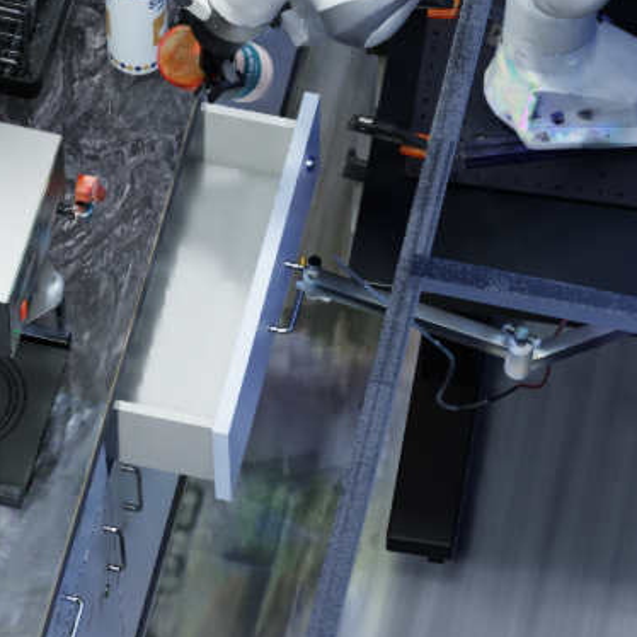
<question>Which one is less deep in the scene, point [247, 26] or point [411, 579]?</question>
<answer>Point [247, 26]</answer>
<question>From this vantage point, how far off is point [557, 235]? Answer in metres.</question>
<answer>4.66 m</answer>
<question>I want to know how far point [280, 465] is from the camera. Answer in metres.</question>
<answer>5.37 m</answer>
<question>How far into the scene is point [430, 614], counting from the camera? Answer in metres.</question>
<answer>5.25 m</answer>
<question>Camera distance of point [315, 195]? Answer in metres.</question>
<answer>5.60 m</answer>
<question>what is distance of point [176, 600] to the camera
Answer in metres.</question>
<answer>5.25 m</answer>
